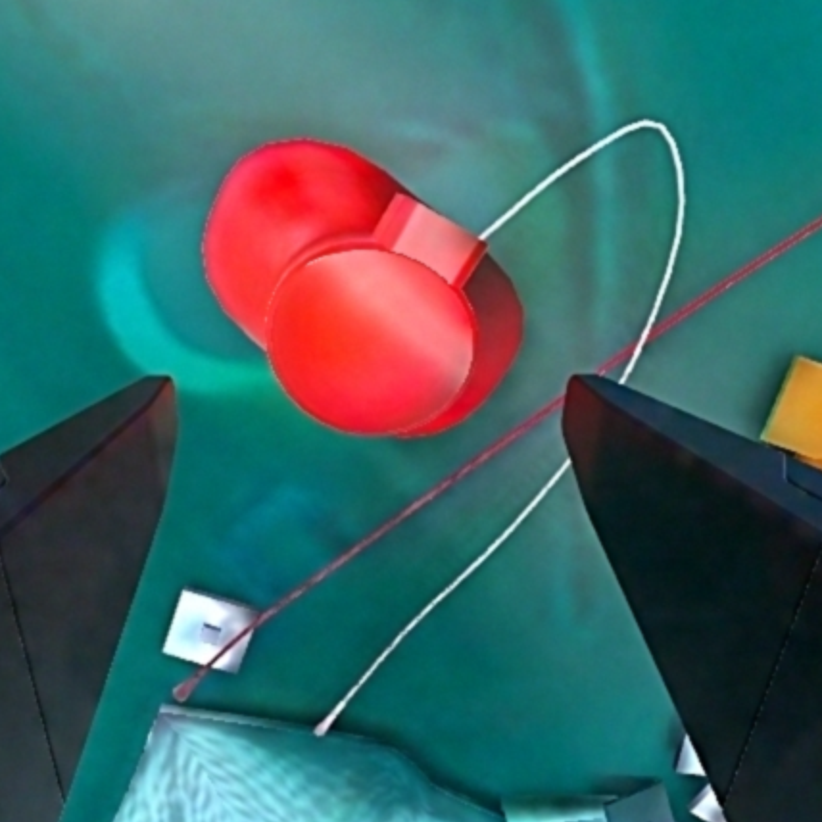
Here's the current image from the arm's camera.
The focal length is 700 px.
In the left-right direction, the spot at column 221, row 746 is displaced from the claw by 3.6 centimeters to the left.
With respect to the gripper tips, the lateral displacement of the spot at column 269, row 753 is 2.2 centimeters to the left.
Projected onto the approach axis, the distance from the fingertips to the spot at column 221, row 746 comes to 3.3 centimeters.
The depth at the spot at column 269, row 753 is 19.7 centimeters.
